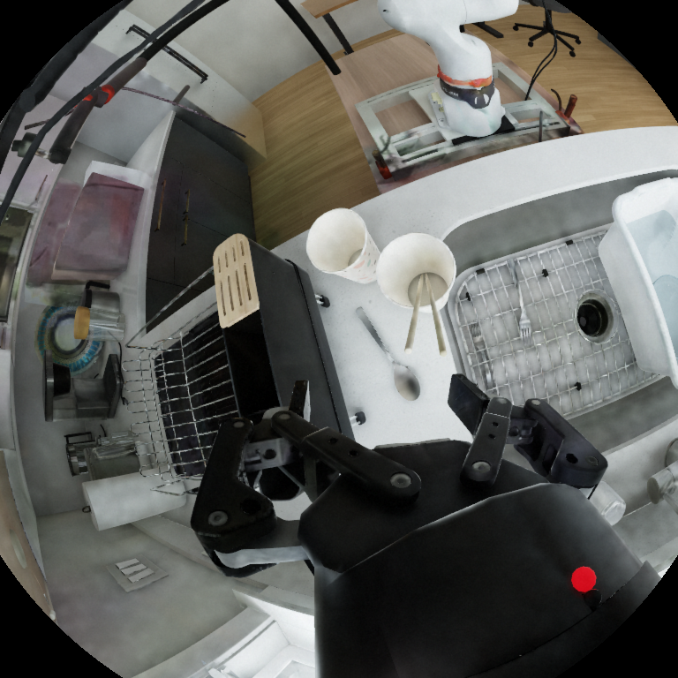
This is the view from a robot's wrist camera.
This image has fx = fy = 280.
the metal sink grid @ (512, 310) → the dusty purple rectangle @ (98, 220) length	144.6 cm
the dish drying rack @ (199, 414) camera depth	50.9 cm
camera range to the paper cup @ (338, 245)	40.1 cm
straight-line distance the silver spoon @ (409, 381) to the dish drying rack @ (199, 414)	41.8 cm
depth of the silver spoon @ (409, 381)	38.1 cm
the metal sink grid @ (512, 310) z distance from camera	50.3 cm
